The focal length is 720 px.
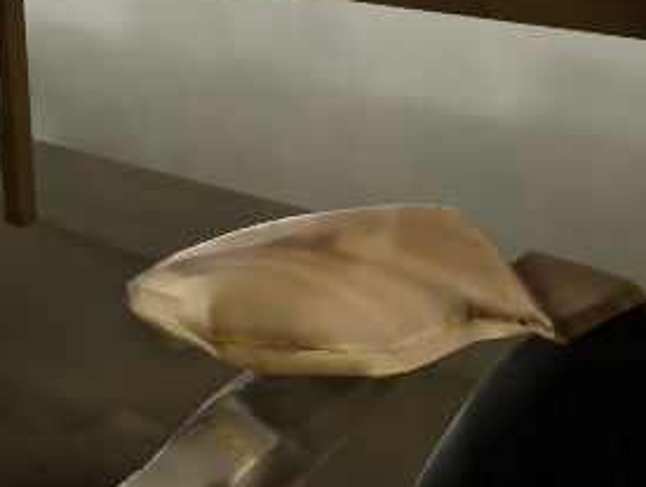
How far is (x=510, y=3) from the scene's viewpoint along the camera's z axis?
0.427m

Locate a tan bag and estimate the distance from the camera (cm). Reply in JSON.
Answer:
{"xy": [224, 302], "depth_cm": 16.5}

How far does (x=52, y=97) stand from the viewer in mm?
2325

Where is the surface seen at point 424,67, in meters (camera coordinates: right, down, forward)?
(0.246, -0.446, 1.818)

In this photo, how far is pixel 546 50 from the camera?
1698mm

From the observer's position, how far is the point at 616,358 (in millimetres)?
341

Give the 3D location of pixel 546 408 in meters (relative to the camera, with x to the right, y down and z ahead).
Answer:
(0.100, 0.074, 0.346)

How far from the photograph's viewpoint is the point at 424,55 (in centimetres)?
180.7

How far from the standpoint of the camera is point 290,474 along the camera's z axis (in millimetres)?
183

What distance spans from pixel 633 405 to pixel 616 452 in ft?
0.068

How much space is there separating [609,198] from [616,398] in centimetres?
155.3

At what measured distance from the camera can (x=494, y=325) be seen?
0.176 meters

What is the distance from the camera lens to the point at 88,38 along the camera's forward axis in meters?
2.183

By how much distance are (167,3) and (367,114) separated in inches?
26.67
